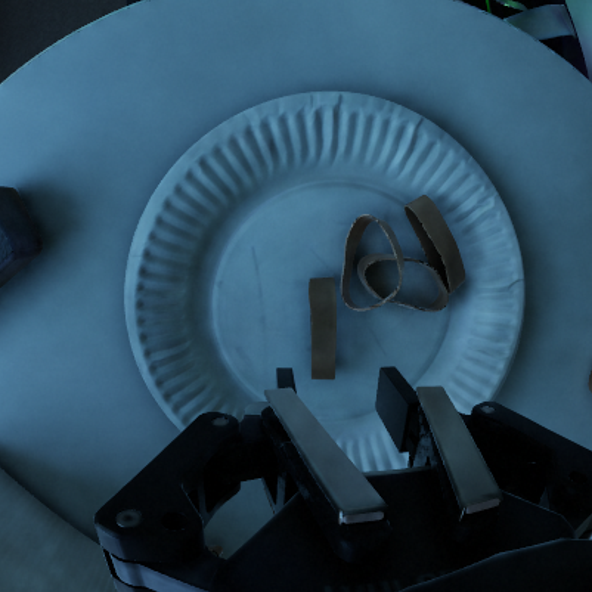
What's the range from the camera to the rubber band seen at column 324, row 335? I need it in centimetres. Answer: about 20.1 cm
Between the spot at pixel column 81, row 112 and the spot at pixel column 138, row 446, which is nearer the lens? Answer: the spot at pixel column 81, row 112
depth of the spot at pixel column 247, row 344
I need it in centimetres. Answer: about 21.7 cm
Estimate the distance between the camera and the spot at pixel column 25, row 425. I need it in centimetres. Answer: about 22.3 cm
Between the spot at pixel column 138, row 446 and the rubber band seen at column 324, row 335, what's the distance? I need it in centimetres. Answer: about 14.5 cm
